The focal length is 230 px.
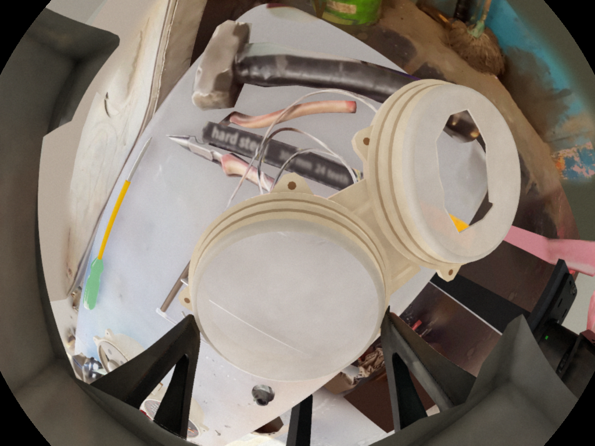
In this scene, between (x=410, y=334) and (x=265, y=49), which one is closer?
(x=410, y=334)

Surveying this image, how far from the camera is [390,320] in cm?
9.0

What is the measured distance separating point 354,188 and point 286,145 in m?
0.12

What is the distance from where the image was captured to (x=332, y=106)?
0.18 meters

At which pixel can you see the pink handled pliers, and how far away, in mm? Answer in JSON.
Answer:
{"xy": [235, 166], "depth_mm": 198}

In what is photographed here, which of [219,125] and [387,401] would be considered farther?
[387,401]

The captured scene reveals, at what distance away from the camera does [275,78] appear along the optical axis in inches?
6.66

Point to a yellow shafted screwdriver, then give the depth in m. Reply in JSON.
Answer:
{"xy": [93, 291], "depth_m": 0.221}

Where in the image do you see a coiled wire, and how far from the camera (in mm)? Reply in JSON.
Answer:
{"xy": [310, 149], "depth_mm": 186}

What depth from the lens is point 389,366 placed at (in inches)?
3.36

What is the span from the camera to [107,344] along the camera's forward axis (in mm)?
193

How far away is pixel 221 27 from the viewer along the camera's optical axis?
0.16 meters

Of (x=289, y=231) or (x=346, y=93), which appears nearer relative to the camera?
(x=289, y=231)

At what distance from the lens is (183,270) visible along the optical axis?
212 mm

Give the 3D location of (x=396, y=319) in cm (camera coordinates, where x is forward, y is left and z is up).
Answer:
(8.9, -4.4, -4.3)

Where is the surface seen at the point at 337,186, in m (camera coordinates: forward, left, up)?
(0.193, -0.035, 0.031)

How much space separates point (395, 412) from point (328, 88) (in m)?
0.23

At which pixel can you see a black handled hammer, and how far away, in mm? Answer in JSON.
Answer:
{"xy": [295, 67], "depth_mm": 160}

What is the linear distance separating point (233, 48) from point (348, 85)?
0.367 ft

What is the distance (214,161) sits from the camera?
203mm

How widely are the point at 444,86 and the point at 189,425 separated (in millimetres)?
409
